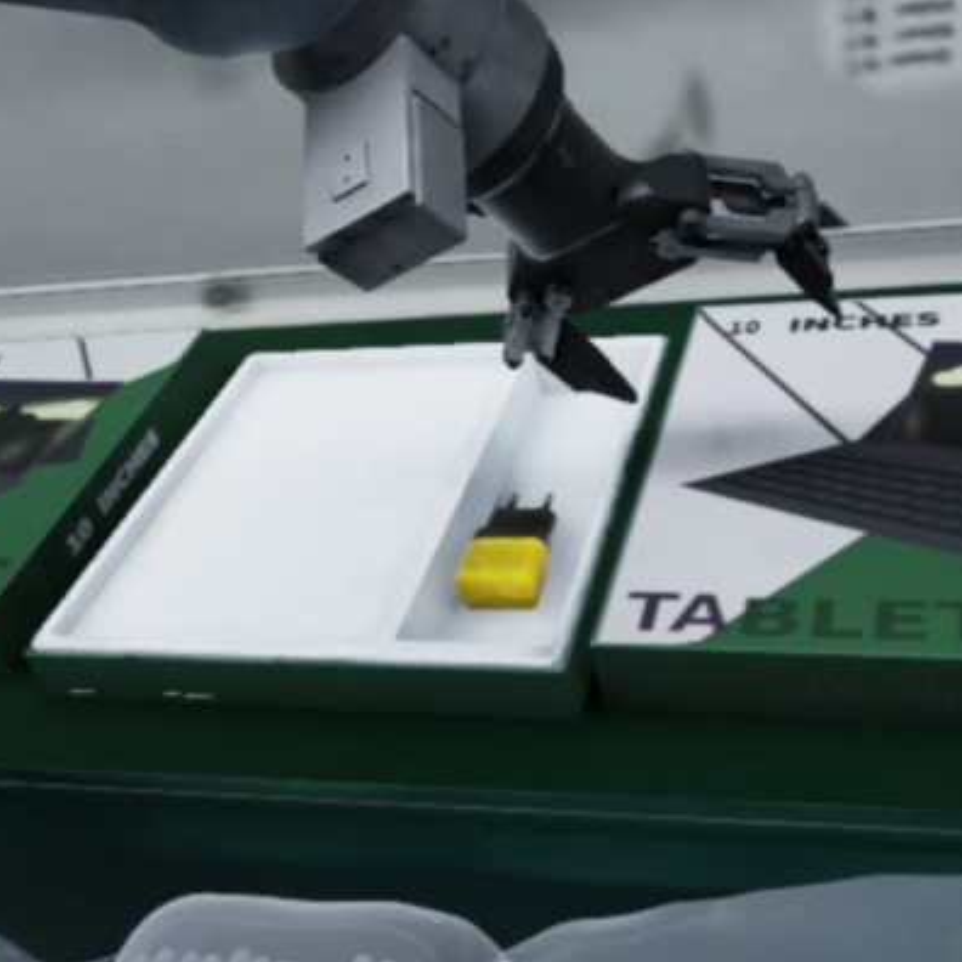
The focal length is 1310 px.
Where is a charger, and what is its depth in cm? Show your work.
Pixel: (516, 550)
Endpoints: (471, 538), (551, 564)
Size in the image = sqrt((551 - 471)^2 + (564 - 538)^2) = 84 px
Physical size ≈ 4.0 cm
Depth = focal length * physical size / size in the image = 1310 * 4.0 / 84 = 62.4 cm
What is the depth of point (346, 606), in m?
0.601
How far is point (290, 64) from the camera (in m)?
0.420
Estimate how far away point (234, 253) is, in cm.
89.5
